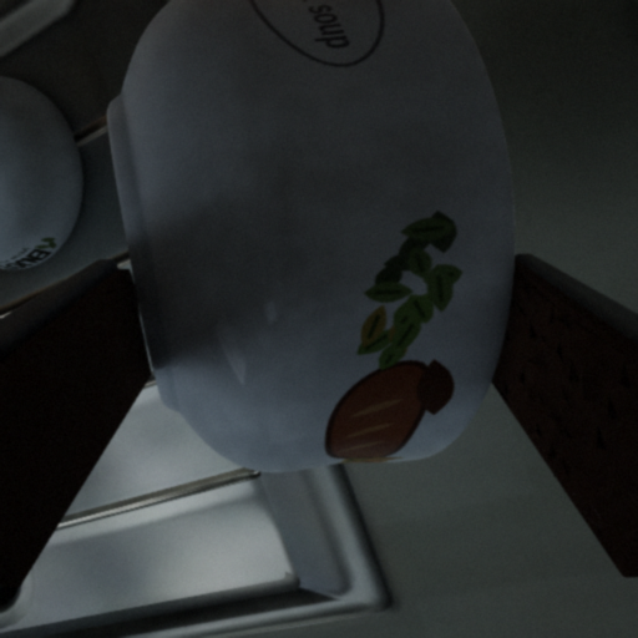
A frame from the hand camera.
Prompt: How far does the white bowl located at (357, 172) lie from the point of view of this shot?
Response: About 69 millimetres.

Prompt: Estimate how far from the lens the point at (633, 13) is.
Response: 223 millimetres.

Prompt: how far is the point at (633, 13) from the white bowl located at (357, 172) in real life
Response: The distance is about 261 millimetres.

